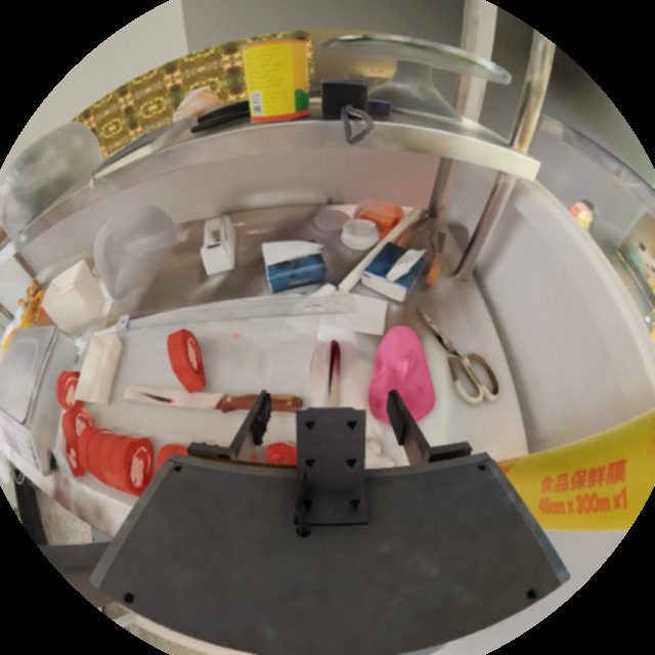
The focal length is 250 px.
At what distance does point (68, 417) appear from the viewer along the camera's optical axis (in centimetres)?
24.3

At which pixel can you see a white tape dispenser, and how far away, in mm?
[213, 256], 463 mm

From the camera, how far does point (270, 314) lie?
42.6 centimetres

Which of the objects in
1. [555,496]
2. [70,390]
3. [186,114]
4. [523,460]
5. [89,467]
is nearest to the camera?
[555,496]

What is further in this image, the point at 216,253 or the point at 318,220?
the point at 318,220

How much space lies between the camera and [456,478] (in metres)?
0.088

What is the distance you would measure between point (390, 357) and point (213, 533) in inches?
13.05

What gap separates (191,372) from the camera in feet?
1.049

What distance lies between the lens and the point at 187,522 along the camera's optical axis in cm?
6.4

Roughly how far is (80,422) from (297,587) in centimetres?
49.2

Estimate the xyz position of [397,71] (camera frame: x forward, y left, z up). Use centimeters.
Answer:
(24.0, -11.3, 41.4)

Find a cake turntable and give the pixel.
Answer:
(406,90)

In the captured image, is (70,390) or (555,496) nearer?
(555,496)

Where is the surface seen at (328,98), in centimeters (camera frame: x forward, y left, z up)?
(18.8, -0.1, 24.3)

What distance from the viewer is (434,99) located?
24.8 centimetres

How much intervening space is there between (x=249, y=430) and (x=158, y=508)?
81 millimetres

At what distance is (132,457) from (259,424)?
10.48 inches

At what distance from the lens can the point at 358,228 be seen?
0.518 metres

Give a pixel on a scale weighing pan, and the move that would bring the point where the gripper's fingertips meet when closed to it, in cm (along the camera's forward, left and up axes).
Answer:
[44,339], offset (9.1, 61.3, 3.5)

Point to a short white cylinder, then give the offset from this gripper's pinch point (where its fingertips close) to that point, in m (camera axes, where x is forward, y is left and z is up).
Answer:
(364, 237), offset (0.299, -0.077, 0.248)

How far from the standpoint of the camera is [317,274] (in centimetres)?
44.5
